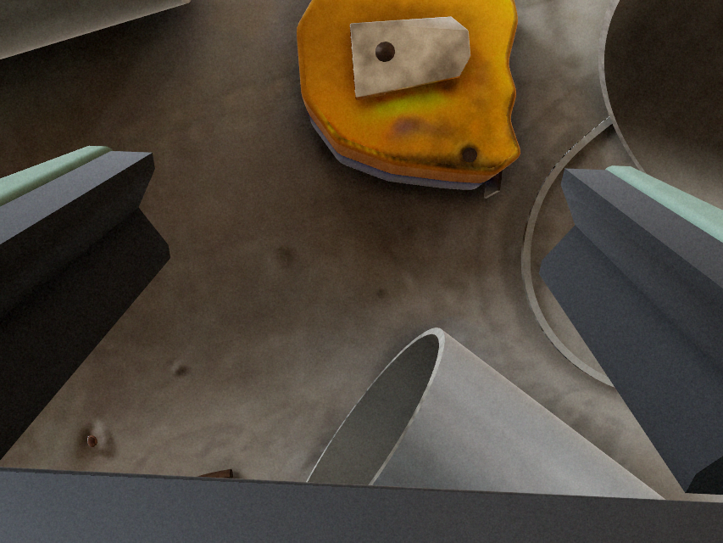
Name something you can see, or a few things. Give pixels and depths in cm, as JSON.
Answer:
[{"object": "thin curved strip", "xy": [536, 210], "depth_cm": 17.2}]

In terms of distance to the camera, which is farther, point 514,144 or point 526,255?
point 526,255

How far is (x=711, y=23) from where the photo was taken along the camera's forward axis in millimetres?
161

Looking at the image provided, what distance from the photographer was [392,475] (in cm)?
9.9

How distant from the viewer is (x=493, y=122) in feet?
0.471

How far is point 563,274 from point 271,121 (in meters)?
0.127

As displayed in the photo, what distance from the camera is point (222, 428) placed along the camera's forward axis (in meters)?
0.175

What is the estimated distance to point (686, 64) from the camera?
0.165 meters

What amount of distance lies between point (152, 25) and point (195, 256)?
0.289 ft

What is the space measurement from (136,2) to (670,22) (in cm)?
16.5

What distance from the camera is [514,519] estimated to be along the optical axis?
0.023 metres

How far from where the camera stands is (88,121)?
175 millimetres

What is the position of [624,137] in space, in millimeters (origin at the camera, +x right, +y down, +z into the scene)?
(94, -48, 170)

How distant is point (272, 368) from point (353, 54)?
4.40 inches

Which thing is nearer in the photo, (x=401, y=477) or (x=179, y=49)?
(x=401, y=477)

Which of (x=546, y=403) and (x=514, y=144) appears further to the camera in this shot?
(x=546, y=403)

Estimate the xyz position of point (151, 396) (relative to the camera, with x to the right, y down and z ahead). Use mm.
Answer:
(-80, 47, 175)

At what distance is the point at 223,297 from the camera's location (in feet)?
0.575
